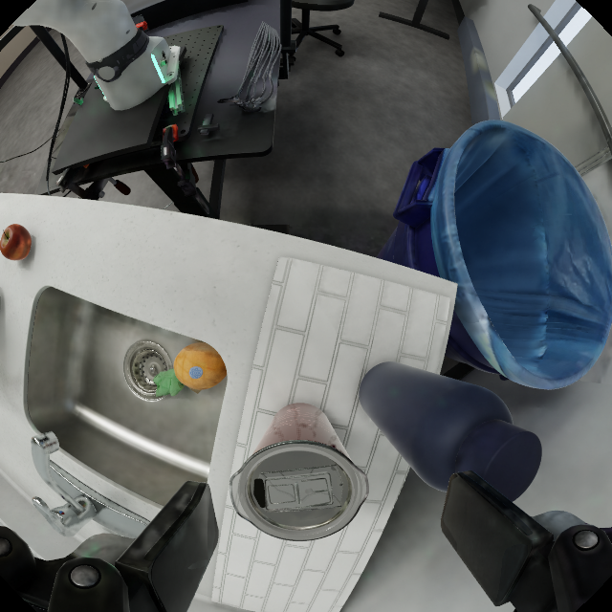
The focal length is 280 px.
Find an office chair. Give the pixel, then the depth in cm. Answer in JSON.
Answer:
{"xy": [324, 5], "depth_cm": 88.1}

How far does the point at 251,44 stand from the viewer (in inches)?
18.36

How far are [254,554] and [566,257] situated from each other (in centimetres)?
95.4

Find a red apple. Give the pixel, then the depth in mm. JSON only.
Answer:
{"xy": [13, 236], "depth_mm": 274}

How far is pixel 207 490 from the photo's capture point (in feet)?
0.195

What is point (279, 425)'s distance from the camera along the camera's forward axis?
0.221 m

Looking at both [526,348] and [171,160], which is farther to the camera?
[526,348]

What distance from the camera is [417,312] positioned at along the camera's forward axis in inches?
12.59

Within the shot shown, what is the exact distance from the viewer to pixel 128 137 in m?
0.380

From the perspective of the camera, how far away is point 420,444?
138 millimetres

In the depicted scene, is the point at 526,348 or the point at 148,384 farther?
the point at 526,348

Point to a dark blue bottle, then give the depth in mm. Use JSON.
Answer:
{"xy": [428, 400], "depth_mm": 156}

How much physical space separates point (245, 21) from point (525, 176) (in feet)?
2.848

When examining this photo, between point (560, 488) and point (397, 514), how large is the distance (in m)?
0.385

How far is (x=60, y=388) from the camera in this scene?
16.25 inches

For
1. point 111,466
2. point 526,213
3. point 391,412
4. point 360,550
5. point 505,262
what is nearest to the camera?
point 391,412

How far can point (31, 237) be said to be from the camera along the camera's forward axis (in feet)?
1.042

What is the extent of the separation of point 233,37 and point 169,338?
29.51 inches

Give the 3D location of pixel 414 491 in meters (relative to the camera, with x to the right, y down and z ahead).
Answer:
(0.280, 0.478, 0.579)

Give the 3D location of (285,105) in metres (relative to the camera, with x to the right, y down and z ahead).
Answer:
(-0.116, -1.132, 1.305)
